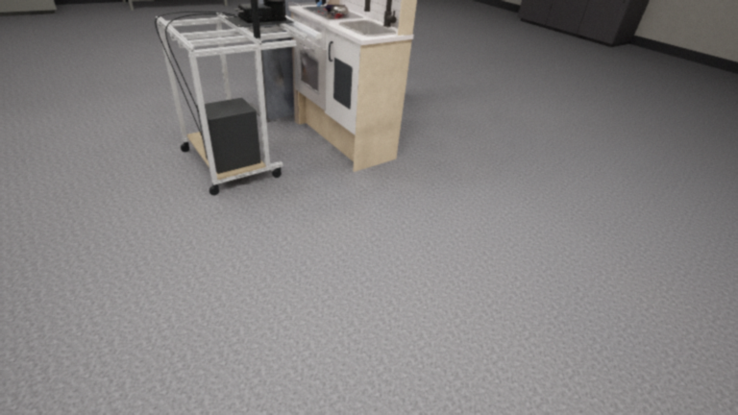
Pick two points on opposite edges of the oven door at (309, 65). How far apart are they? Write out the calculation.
Real span ≈ 30.6 cm
Edge pixels: (309, 40), (309, 99)
Span in the image = 99 − 40 = 59 px
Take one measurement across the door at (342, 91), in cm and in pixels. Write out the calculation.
Real span ≈ 40.7 cm
Edge pixels: (342, 124), (343, 36)
Span in the image = √((343 − 342)² + (124 − 36)²) = 88 px
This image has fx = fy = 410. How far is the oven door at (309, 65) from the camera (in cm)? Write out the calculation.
Distance = focal length × real span ÷ span in the image = 410 × 30.6 ÷ 59 = 212.6 cm
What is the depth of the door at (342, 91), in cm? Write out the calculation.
Distance = focal length × real span ÷ span in the image = 410 × 40.7 ÷ 88 = 189.6 cm
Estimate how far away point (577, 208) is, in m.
1.947
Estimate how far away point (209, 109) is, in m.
1.717
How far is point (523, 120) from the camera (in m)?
2.743
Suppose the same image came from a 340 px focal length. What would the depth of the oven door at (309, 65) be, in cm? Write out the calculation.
Distance = focal length × real span ÷ span in the image = 340 × 30.6 ÷ 59 = 176.3 cm
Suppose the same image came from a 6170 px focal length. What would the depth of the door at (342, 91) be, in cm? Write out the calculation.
Distance = focal length × real span ÷ span in the image = 6170 × 40.7 ÷ 88 = 2853.6 cm
